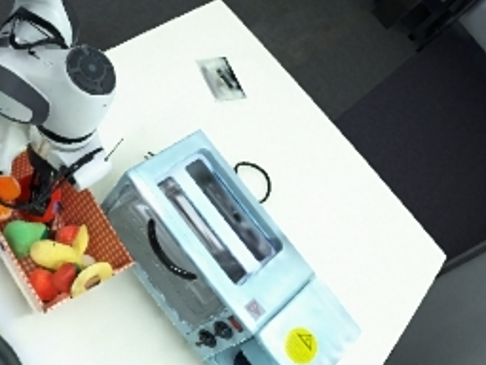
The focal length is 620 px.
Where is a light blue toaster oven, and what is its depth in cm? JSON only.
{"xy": [262, 346], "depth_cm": 90.7}
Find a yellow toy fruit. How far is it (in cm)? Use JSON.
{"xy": [38, 249], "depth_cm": 94.2}
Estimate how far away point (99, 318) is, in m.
1.009
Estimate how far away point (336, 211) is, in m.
1.428
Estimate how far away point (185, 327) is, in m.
1.021
